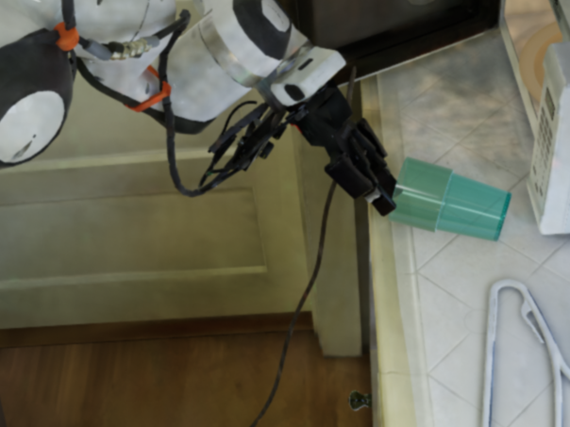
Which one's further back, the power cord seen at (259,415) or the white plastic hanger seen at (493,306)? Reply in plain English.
Looks like the power cord.
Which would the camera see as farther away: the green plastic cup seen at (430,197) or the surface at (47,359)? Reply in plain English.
The surface at (47,359), by depth.
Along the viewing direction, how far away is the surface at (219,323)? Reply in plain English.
Depth: 7.7 ft.
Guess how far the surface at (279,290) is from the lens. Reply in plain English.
Its depth is about 7.5 ft.
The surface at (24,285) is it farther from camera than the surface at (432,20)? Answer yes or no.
Yes
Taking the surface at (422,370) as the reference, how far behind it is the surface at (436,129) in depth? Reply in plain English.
Around 0.9 ft deeper.
